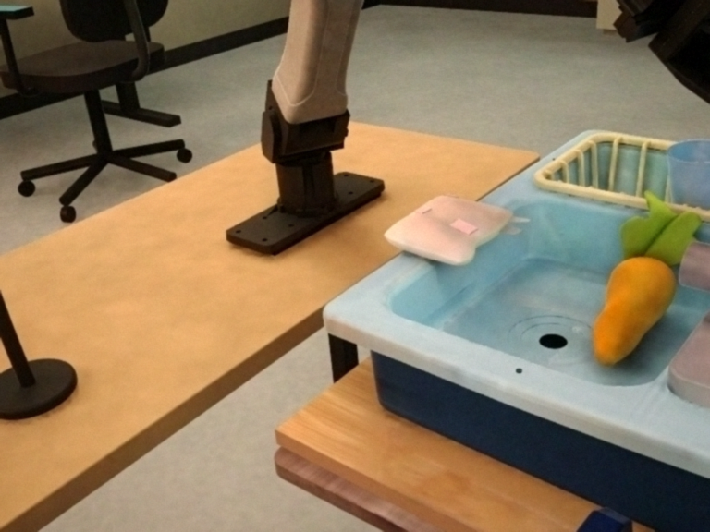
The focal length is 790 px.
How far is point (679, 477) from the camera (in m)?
0.391
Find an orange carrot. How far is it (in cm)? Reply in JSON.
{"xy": [641, 282], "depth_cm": 52.4}
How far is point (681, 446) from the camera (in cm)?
36.3
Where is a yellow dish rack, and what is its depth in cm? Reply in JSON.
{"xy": [573, 151], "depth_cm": 68.2}
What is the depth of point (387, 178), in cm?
97.9
